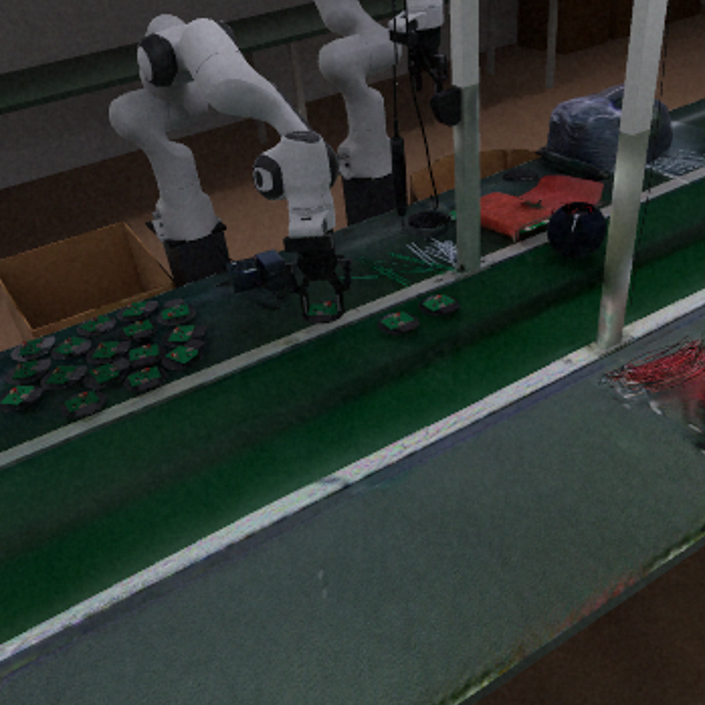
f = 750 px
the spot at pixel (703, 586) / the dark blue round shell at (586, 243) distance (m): 0.90
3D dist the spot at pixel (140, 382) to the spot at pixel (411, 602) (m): 0.77
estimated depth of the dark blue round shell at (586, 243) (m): 1.72
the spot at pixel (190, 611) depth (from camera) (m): 1.03
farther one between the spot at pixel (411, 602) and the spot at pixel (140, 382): spot at pixel (140, 382)
